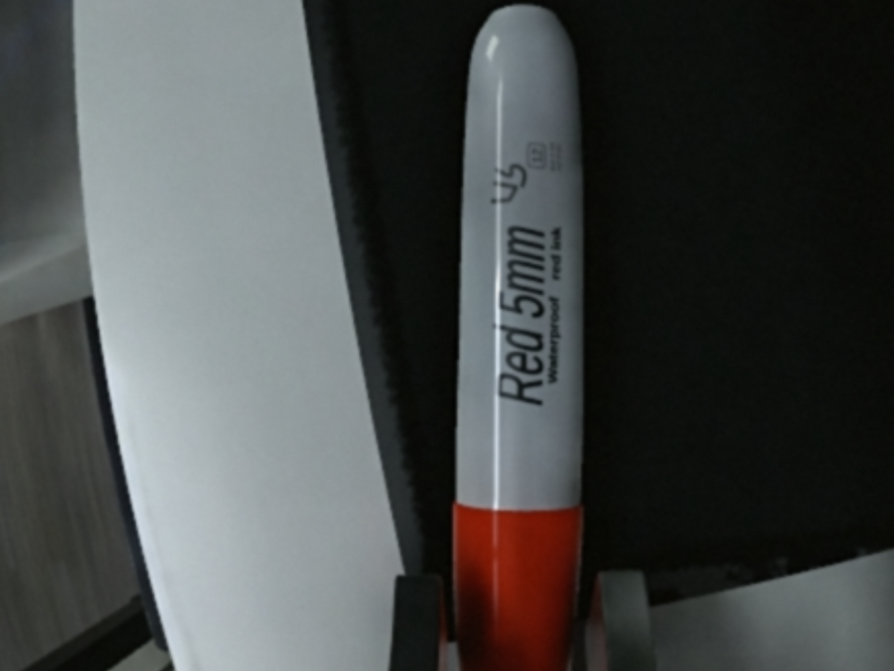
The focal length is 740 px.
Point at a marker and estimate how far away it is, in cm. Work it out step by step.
Position in the image: (525, 151)
Opposite edges: (461, 257), (582, 257)
Size in the image = 582 - 461 = 121 px
True size ≈ 2.0 cm
Depth = focal length × true size / size in the image = 740 × 2.0 / 121 = 12.2 cm
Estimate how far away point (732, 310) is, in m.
0.13
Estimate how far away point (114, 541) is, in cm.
117.8
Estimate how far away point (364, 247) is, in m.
0.13
